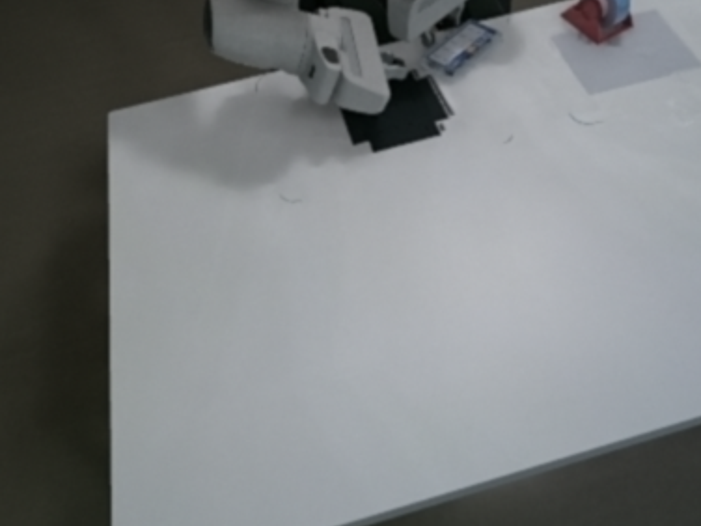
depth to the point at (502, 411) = 679 millimetres.
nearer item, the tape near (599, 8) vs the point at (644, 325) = The point at (644, 325).
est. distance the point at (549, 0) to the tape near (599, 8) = 1455 millimetres.
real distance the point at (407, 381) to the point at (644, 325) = 270 millimetres.
